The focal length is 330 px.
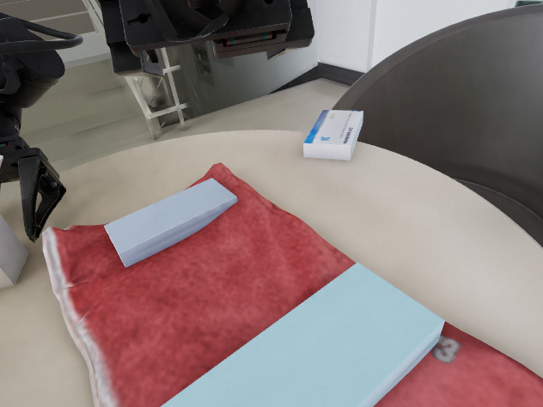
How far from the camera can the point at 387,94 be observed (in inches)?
35.88

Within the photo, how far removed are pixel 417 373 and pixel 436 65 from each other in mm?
884

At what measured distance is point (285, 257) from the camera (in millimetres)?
255

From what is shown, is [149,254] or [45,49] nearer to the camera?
[149,254]

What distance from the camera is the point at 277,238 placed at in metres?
0.275

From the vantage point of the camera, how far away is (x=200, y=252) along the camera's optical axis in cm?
27.3

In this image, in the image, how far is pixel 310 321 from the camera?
7.52 inches

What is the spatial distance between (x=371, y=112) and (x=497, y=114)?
28.6 cm

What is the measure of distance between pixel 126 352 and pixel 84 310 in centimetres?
5.4

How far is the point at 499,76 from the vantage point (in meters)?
0.819

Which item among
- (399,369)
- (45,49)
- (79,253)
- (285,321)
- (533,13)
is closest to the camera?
(399,369)

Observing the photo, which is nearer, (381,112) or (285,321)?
(285,321)

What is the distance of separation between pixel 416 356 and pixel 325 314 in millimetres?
50

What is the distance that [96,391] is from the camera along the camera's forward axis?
19.7 cm

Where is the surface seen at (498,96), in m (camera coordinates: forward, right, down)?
(0.826, 0.535, -0.253)

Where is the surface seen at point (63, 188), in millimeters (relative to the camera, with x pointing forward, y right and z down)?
(364, -235, -17)

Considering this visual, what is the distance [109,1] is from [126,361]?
0.762 feet

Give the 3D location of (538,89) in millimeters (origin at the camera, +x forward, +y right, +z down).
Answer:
(778, 588, -252)

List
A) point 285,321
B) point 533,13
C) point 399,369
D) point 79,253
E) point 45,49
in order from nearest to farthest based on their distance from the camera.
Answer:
point 399,369 < point 285,321 < point 79,253 < point 45,49 < point 533,13

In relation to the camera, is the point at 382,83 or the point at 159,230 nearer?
the point at 159,230

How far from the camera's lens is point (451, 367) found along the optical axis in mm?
182

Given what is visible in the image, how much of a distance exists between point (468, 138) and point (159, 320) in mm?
890

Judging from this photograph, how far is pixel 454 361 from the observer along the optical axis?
18.4 centimetres
